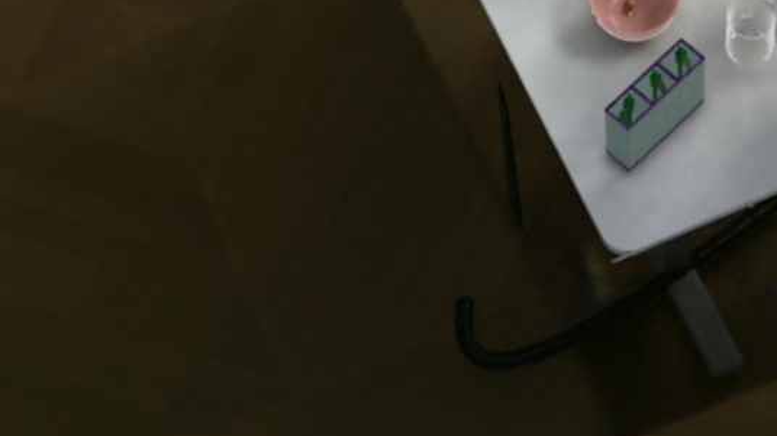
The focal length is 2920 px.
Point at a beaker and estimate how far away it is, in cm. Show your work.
Position in the image: (753, 26)
Edges: (726, 30), (773, 30)
Size in pixels = 773 − 726 = 47 px
Real size ≈ 7.4 cm
Depth = focal length × real size ÷ size in pixels = 2920 × 7.4 ÷ 47 = 459.7 cm
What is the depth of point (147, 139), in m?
5.435
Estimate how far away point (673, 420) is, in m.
5.156
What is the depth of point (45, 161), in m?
5.422
